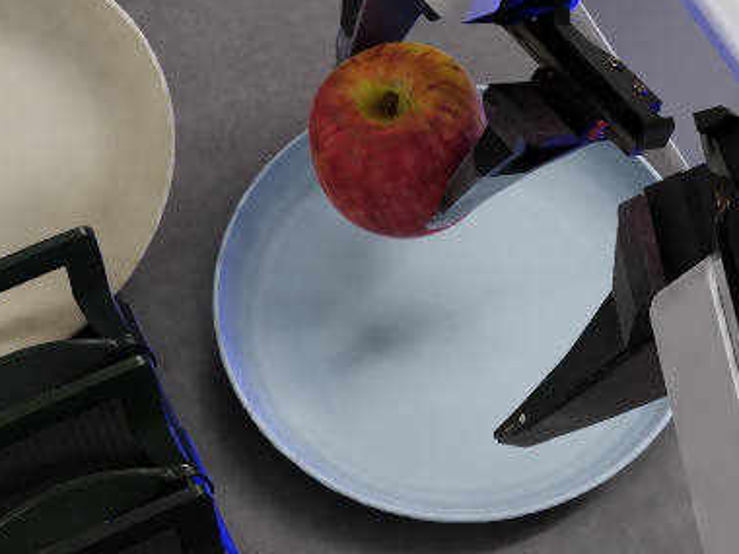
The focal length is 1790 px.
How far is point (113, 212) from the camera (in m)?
0.726
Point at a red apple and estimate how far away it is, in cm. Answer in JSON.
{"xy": [409, 146], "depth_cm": 64.4}
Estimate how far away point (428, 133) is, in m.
0.645
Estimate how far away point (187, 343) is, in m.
0.733
